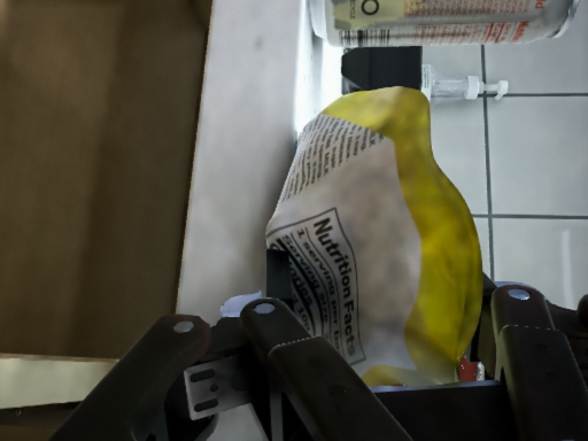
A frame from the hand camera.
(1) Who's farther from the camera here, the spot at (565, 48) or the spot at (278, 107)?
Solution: The spot at (565, 48).
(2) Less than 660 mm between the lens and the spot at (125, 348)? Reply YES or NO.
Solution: YES.
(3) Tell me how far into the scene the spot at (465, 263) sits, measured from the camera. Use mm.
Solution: Approx. 112 mm.
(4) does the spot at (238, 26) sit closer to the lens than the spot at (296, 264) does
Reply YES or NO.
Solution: NO.
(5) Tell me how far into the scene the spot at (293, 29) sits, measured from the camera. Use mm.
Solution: Approx. 205 mm.
